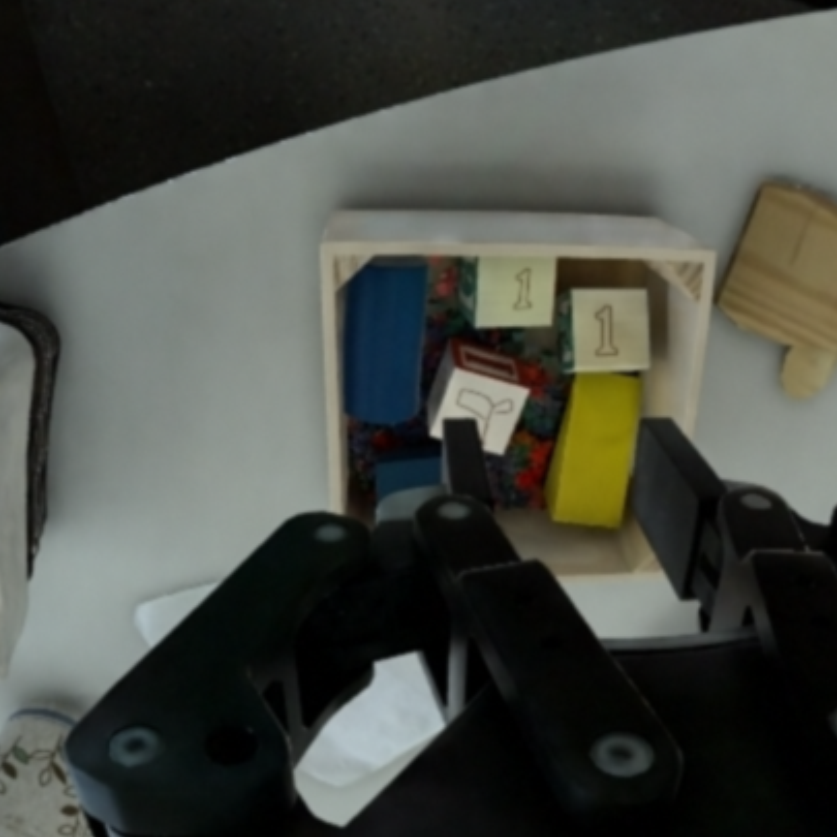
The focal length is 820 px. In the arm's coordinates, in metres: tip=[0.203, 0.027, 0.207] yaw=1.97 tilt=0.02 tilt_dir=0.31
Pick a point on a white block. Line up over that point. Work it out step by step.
White block: at (482, 387)
Where the gripper would land: (486, 297)
Offset right in the picture ≈ -0.001 m
Offset up in the picture ≈ -0.033 m
Picture right, in the arm's axes = (cos(yaw), sin(yaw)) = (cos(1.97), sin(1.97)) = (-0.389, 0.921)
Picture up, in the arm's axes = (-sin(yaw), cos(yaw)) = (-0.921, -0.389)
Move = offset right × picture right + offset up × picture up = -0.001 × (-0.389, 0.921) + (-0.033) × (-0.921, -0.389) = (0.031, 0.012) m
Goal = tip + move = (0.203, 0.027) + (0.031, 0.012) = (0.234, 0.039) m
Length of the move = √(0.031² + 0.012²) = 0.033 m
Lined up to begin with (within 0.02 m)? 0.033 ≥ 0.02, so no
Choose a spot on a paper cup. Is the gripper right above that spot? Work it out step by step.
Paper cup: at (17, 823)
Where the gripper would land: (486, 297)
Offset right in the picture ≈ -0.210 m
Offset up in the picture ≈ -0.226 m
Picture right, in the arm's axes = (cos(yaw), sin(yaw)) = (cos(1.97), sin(1.97)) = (-0.389, 0.921)
Picture up, in the arm's axes = (-sin(yaw), cos(yaw)) = (-0.921, -0.389)
Move = offset right × picture right + offset up × picture up = -0.210 × (-0.389, 0.921) + (-0.226) × (-0.921, -0.389) = (0.290, -0.105) m
Goal = tip + move = (0.203, 0.027) + (0.290, -0.105) = (0.493, -0.078) m
Length of the move = √(0.290² + (-0.105)²) = 0.308 m
Lined up (within 0.02 m)? 0.308 ≥ 0.02, so no
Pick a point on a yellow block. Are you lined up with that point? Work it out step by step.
Yellow block: at (600, 478)
Where the gripper would land: (486, 297)
Offset right in the picture ≈ 0.051 m
Offset up in the picture ≈ -0.078 m
Picture right, in the arm's axes = (cos(yaw), sin(yaw)) = (cos(1.97), sin(1.97)) = (-0.389, 0.921)
Picture up, in the arm's axes = (-sin(yaw), cos(yaw)) = (-0.921, -0.389)
Move = offset right × picture right + offset up × picture up = 0.051 × (-0.389, 0.921) + (-0.078) × (-0.921, -0.389) = (0.052, 0.077) m
Goal = tip + move = (0.203, 0.027) + (0.052, 0.077) = (0.255, 0.104) m
Length of the move = √(0.052² + 0.077²) = 0.093 m
Lined up (within 0.02 m)? 0.093 ≥ 0.02, so no
